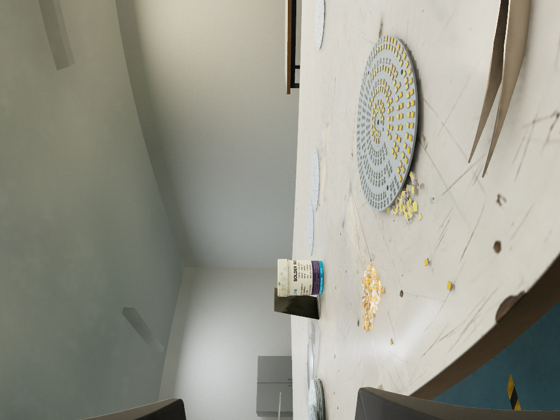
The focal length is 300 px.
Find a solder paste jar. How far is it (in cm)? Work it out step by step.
Position in the image: (299, 280)
Edges: (287, 277), (325, 277)
Apparent span = 325 − 287 = 38 px
Real span ≈ 5.9 cm
Depth = focal length × real span ÷ apparent span = 300 × 5.9 ÷ 38 = 46.6 cm
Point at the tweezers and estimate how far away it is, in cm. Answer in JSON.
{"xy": [509, 64], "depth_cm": 5.6}
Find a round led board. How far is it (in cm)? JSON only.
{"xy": [382, 102], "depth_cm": 17.5}
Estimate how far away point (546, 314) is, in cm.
68.1
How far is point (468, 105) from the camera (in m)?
0.090
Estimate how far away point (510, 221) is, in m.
0.075
